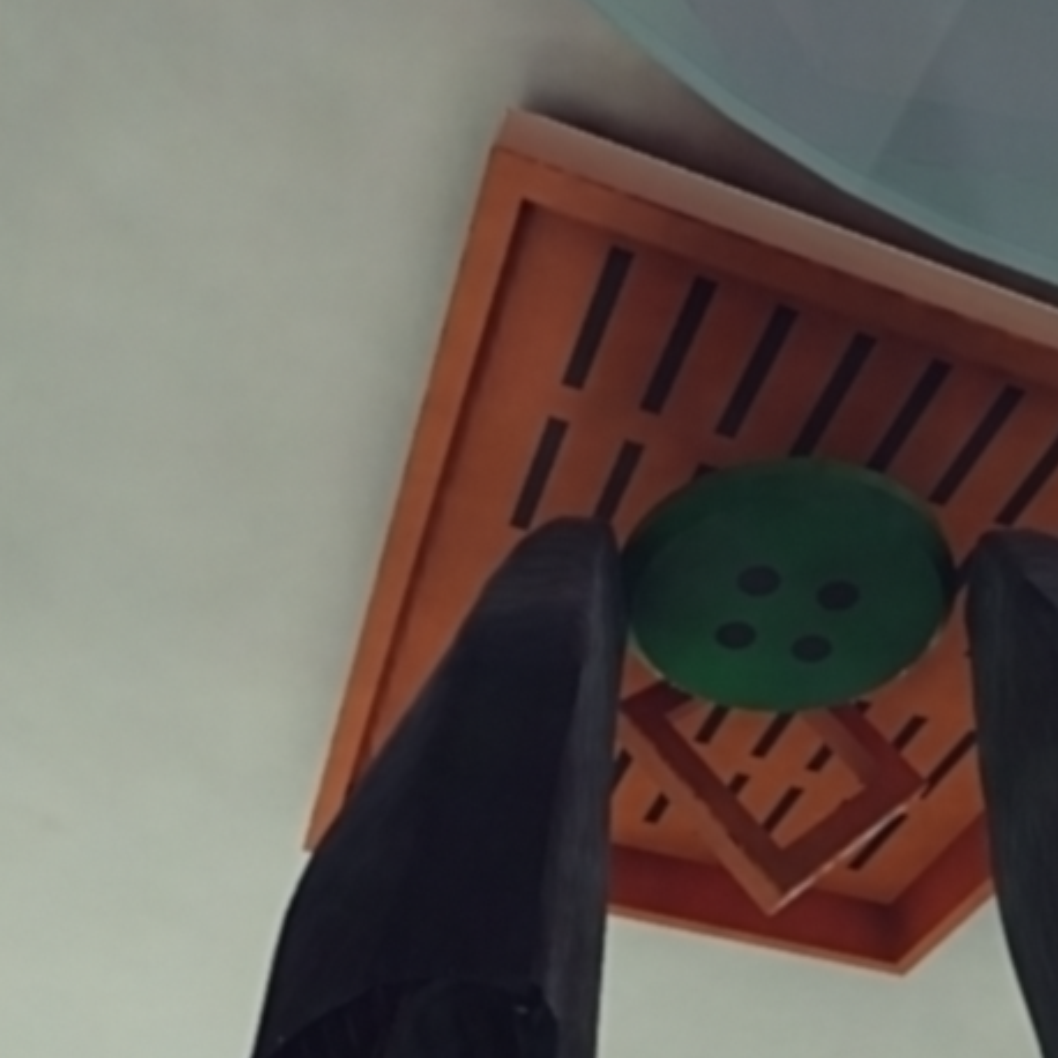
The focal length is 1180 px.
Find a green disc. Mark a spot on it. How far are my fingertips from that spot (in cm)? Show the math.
Where the fingertips would meet: pixel (785, 547), depth: about 10.4 cm
Green disc: pixel (809, 592), depth: about 10.1 cm
Ahead = object depth - fingertip depth = 10.1 - 10.4 = -0.3 cm
Right of the fingertips: about 0.2 cm
Down from the fingertips: about 0.4 cm
Total distance = sqrt(ahead^2 + right^2 + down^2) = sqrt((-0.3)^2 + 0.2^2 + 0.4^2) = 0.5 cm
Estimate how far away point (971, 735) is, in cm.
15.2
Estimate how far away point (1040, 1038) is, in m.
0.079
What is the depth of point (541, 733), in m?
0.065
